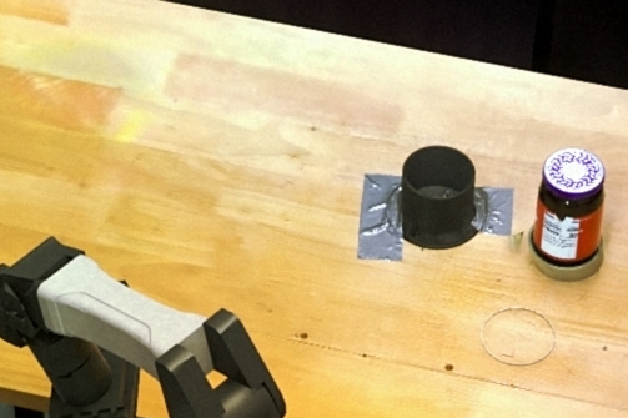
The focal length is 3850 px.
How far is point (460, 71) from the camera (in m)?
4.35
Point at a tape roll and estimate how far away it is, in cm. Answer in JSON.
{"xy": [573, 275], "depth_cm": 414.2}
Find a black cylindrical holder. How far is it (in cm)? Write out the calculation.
Position in the image: (422, 186)
Endpoints: (436, 144), (441, 249)
Apparent size = √((441 - 436)² + (249 - 144)²) = 105 px
Physical size ≈ 11.4 cm
Distance from the camera = focal length × physical size / apparent size = 3850 × 11.4 / 105 = 418.0 cm
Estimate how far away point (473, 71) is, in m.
4.35
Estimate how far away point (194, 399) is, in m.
3.53
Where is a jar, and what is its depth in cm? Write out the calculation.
Position in the image: (553, 233)
Endpoints: (534, 220), (601, 229)
Apparent size = √((601 - 534)² + (229 - 220)²) = 68 px
Physical size ≈ 7.2 cm
Distance from the camera = focal length × physical size / apparent size = 3850 × 7.2 / 68 = 407.6 cm
